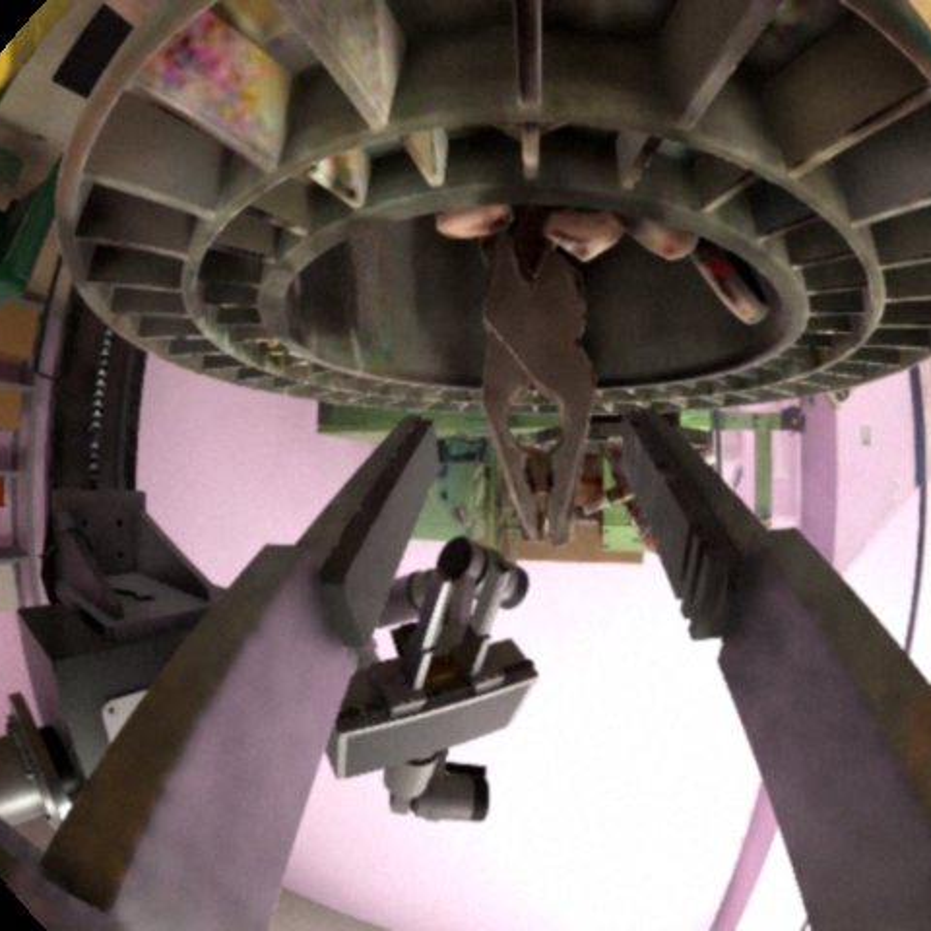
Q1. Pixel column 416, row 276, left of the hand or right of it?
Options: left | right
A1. left

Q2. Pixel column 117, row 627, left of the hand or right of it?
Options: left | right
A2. left

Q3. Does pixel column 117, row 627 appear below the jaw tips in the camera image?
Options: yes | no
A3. yes

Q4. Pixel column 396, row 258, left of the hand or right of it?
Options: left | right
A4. left

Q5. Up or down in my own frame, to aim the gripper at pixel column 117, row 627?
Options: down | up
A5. down

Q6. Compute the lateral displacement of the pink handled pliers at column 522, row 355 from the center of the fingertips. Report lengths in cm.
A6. left 0.2 cm

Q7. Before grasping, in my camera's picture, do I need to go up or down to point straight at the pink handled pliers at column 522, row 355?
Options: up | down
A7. up

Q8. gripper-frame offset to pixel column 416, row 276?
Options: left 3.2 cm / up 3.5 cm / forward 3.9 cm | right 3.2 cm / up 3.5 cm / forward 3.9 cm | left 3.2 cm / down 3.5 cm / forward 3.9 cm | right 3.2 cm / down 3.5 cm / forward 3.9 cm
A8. left 3.2 cm / up 3.5 cm / forward 3.9 cm

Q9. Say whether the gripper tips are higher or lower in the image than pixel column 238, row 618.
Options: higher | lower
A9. higher

